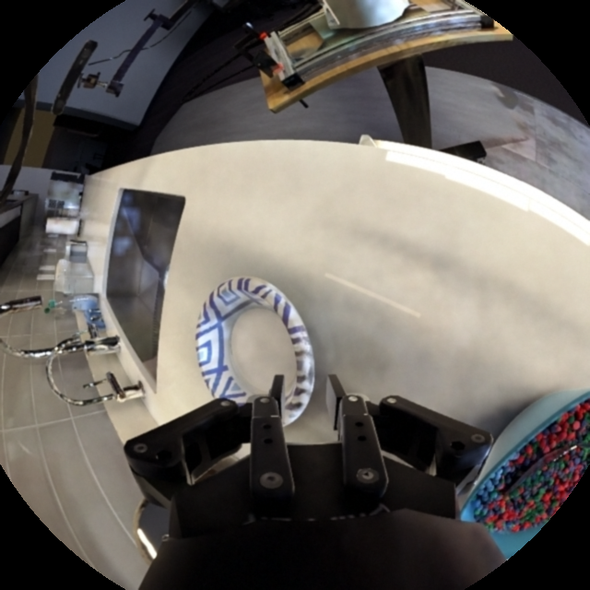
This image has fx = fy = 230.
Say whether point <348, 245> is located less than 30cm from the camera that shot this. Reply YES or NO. YES
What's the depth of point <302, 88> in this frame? 35.4cm
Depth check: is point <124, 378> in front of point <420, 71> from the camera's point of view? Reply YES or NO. NO
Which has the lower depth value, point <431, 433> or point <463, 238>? Point <431, 433>
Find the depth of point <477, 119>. 66.0cm
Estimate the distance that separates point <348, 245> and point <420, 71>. 49.4cm
